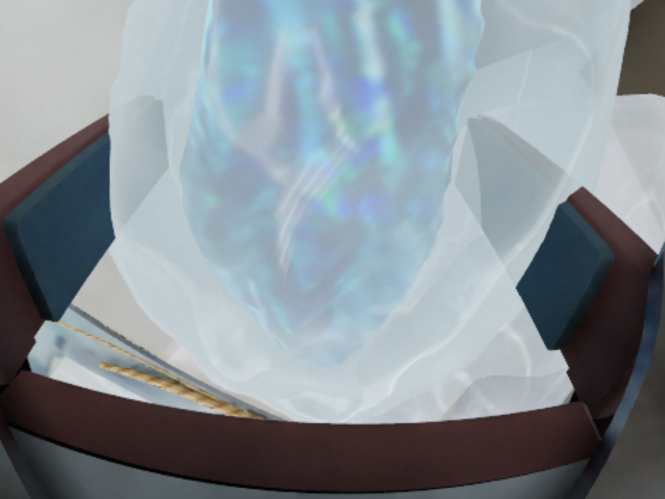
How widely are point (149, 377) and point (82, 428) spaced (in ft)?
0.593

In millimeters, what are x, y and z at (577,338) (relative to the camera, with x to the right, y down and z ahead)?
(38, 15, 54)

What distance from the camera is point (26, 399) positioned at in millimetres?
22

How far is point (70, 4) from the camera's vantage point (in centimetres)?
8.4

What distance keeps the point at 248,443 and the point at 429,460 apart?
12 mm

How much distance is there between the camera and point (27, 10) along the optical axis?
0.083 metres

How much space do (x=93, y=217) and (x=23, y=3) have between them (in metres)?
0.094

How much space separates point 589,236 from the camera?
0.049 meters

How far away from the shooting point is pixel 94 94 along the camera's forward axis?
10.3 cm

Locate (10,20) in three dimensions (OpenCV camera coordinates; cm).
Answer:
(-10.7, -7.2, 8.3)

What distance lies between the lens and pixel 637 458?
1.7 centimetres

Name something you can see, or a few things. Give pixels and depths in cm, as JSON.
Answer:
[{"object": "tan cord", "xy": [160, 384], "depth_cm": 17.9}]

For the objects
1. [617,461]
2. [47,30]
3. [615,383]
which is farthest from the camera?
[47,30]

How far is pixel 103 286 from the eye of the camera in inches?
5.91

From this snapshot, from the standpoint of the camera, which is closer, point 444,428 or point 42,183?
point 444,428

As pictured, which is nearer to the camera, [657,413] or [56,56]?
[657,413]

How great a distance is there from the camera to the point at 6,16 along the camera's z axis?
82mm
